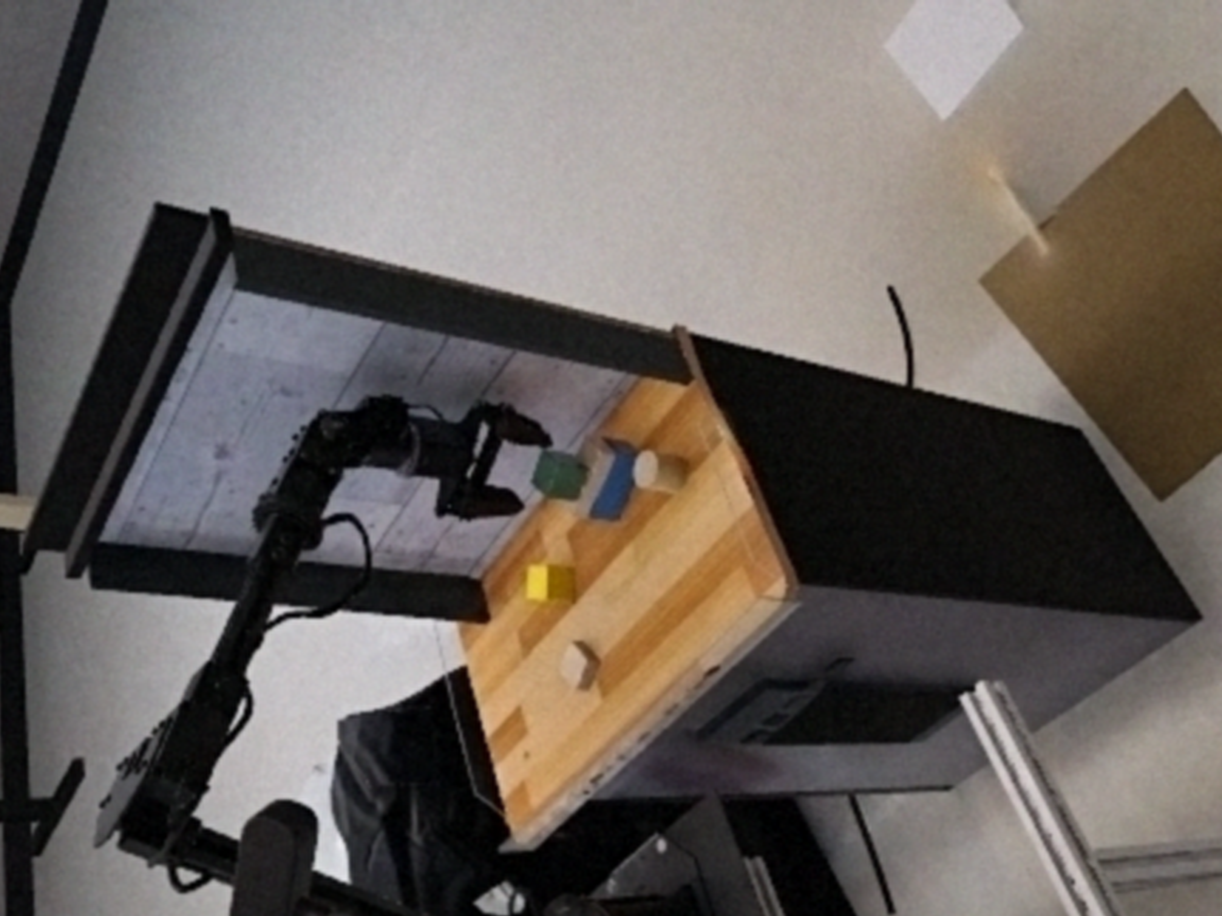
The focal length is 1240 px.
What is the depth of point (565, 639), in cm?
106.0
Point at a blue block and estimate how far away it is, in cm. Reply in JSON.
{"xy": [616, 486], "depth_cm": 99.4}
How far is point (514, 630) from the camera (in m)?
1.128
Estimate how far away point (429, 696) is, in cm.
136.3
